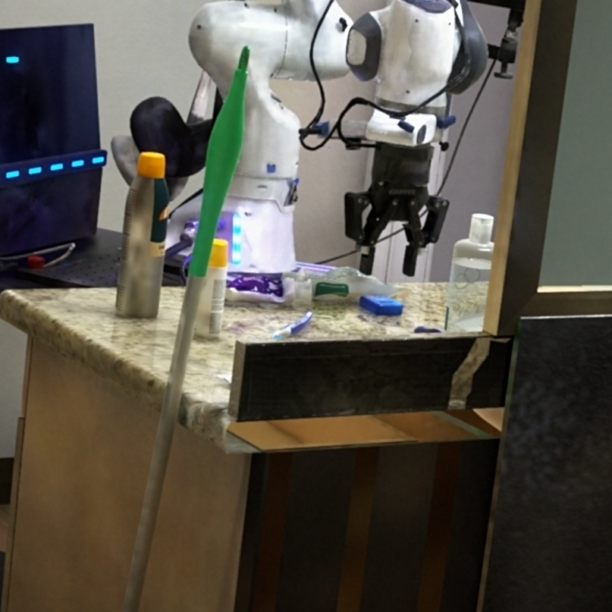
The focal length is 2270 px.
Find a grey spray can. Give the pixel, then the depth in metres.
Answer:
(139, 211), 2.659 metres

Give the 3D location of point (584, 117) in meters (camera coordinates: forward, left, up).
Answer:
(2.459, -0.302, 0.204)

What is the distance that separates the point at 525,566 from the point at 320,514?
29.1 cm

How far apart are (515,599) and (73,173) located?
4.516 ft

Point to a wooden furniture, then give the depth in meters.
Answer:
(20, 444), 2.788 meters

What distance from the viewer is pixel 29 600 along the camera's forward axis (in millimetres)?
2773

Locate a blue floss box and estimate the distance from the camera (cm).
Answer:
(370, 304), 286.6 cm

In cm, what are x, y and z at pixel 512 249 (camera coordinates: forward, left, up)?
(243.6, -22.2, 6.1)

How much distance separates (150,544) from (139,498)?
5.18 inches

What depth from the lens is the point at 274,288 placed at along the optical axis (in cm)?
285.3

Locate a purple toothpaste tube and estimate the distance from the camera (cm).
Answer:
(262, 293), 283.3 cm

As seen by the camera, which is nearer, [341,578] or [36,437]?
[341,578]

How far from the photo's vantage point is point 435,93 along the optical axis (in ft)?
9.117

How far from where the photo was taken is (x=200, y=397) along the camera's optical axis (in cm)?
237.1

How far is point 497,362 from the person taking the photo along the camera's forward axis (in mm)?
2469

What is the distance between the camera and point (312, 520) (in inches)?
93.97

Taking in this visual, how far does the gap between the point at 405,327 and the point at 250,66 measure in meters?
0.604

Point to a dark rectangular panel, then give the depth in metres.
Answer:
(29, 132), 3.549 metres

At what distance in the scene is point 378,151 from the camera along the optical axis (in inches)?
111.19

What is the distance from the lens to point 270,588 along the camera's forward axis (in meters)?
2.386

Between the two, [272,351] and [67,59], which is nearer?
[272,351]

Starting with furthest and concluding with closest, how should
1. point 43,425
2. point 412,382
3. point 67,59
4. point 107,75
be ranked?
point 107,75 > point 67,59 > point 43,425 > point 412,382
